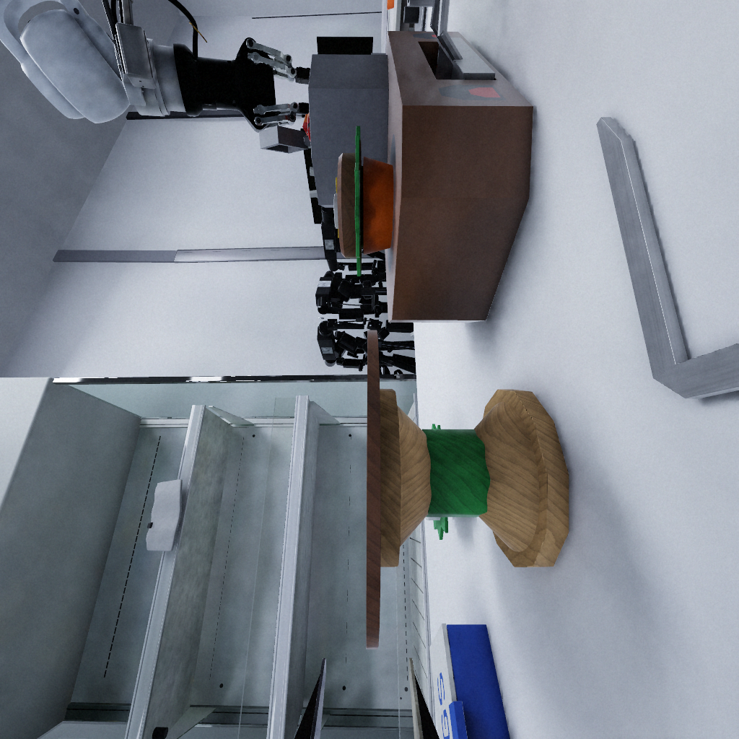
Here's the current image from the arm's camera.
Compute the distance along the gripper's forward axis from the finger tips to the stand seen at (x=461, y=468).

8.6 cm

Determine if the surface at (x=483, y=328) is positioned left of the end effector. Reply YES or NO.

NO

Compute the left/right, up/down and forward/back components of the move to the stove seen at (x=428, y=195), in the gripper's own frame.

3.3 cm to the right, 15.4 cm up, 13.6 cm forward

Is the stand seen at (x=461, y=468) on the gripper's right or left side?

right

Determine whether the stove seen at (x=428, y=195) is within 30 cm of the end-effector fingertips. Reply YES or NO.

YES

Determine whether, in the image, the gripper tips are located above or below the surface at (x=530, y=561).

below

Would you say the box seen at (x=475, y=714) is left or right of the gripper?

right

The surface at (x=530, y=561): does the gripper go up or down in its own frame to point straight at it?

down

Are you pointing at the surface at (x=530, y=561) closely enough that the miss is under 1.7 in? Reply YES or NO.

NO

